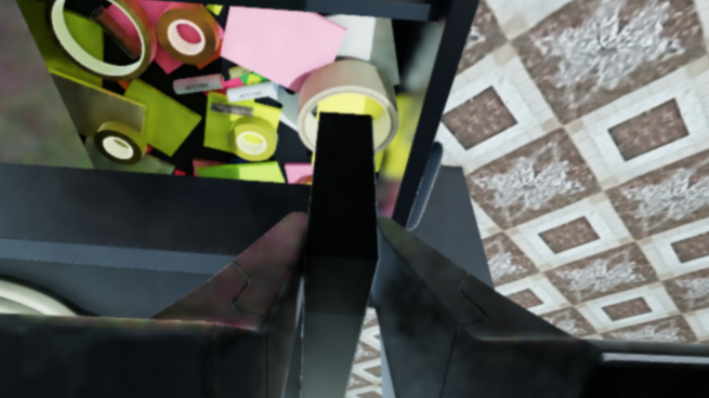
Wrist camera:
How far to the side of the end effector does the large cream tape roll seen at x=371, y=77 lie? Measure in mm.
About 42 millimeters right, I think.
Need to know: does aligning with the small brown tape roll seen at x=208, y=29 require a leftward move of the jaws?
Yes.
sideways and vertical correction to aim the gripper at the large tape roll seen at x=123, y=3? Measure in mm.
It needs 168 millimeters left and 55 millimeters up.
